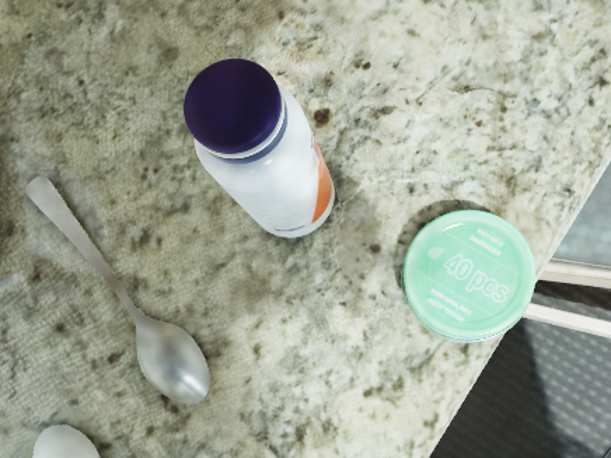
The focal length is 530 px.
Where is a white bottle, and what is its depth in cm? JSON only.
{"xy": [301, 200], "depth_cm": 26.5}
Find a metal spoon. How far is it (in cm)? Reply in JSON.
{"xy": [161, 345], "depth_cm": 29.6}
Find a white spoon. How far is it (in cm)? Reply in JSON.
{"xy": [53, 453], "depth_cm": 29.3}
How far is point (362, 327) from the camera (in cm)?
29.9
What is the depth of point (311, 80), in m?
0.326
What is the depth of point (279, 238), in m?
0.312
